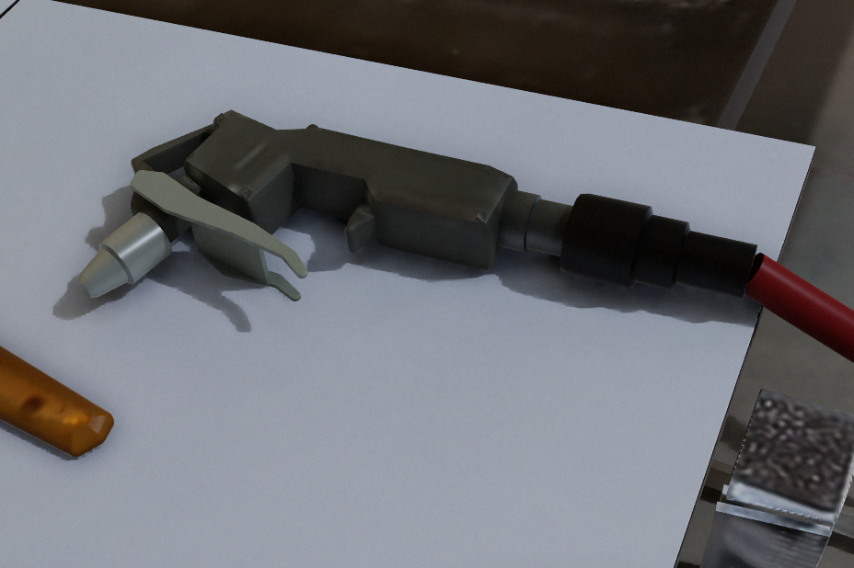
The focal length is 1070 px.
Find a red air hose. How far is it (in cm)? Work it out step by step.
Location: (796, 294)
Edges: (798, 328), (822, 291)
Size in pixels = √((822 - 798)² + (328 - 291)²) = 44 px
Actual size ≈ 1.1 cm
Distance from the camera = focal length × actual size / size in pixels = 1070 × 1.1 / 44 = 26.8 cm
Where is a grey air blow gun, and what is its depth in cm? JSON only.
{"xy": [291, 173], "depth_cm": 30.6}
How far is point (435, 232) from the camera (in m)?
0.287
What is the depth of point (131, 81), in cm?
37.8
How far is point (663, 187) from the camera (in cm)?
30.2
